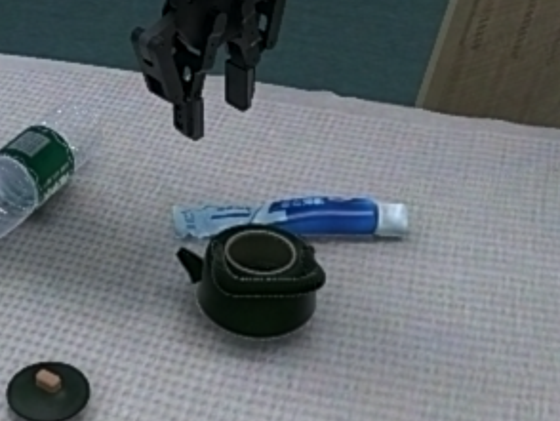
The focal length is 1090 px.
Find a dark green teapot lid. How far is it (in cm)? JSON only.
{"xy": [54, 395], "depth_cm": 77.7}
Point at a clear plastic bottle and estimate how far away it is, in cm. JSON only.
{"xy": [77, 136], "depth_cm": 101.8}
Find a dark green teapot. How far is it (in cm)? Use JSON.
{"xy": [237, 271], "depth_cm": 84.4}
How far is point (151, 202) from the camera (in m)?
1.015
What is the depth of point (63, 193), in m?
1.026
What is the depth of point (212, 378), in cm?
82.2
